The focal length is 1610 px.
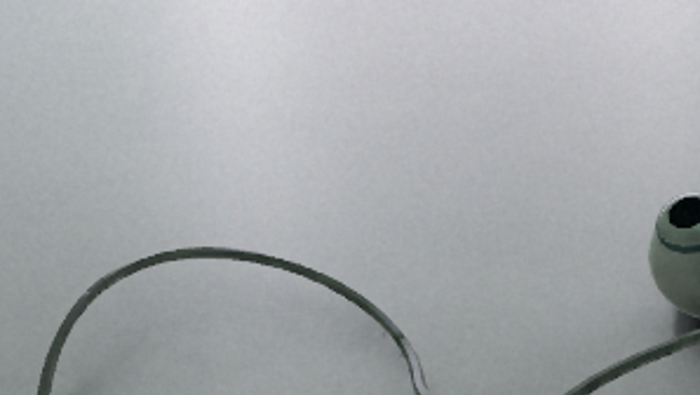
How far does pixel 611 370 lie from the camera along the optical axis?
0.171 metres

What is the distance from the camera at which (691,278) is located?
18.9cm

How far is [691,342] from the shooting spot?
0.171 m

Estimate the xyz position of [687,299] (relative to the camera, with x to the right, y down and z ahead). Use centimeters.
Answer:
(4.1, 1.2, 19.1)

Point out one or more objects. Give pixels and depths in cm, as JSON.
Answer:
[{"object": "earbud", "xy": [691, 250], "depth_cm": 18.8}]

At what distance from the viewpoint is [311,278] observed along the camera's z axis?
0.210m

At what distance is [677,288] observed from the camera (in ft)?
0.627

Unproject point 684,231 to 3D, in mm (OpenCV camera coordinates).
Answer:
(40, 4, 188)

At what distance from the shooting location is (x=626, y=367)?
17.1 cm

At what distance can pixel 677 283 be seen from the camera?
0.626 ft

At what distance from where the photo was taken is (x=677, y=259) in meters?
0.190
